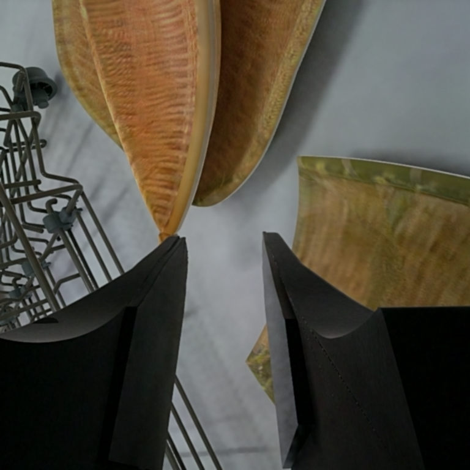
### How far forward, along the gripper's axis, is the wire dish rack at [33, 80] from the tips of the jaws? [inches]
8.6 in forward.

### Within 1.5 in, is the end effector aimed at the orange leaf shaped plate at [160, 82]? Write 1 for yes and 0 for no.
0

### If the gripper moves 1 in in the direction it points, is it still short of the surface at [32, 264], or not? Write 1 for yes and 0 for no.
1

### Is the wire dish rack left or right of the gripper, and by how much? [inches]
Estimate: 6.1 in left.

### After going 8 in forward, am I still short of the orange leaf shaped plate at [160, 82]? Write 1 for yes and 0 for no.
0

